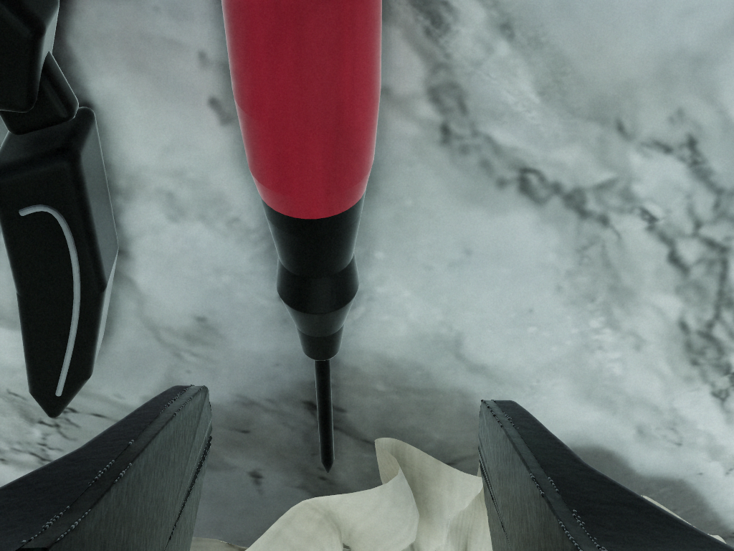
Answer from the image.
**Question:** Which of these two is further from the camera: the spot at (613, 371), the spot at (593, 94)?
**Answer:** Looks like the spot at (613, 371).

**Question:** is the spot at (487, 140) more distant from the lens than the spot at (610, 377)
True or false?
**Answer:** false

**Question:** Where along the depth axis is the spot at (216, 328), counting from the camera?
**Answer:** Approximately 214 mm.

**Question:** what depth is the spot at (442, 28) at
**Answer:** Somewhere near 152 mm.

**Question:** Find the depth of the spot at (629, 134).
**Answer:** Close to 169 mm.

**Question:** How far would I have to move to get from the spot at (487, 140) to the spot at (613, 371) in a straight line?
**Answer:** approx 85 mm

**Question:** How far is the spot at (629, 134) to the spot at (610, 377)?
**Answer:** 81 mm

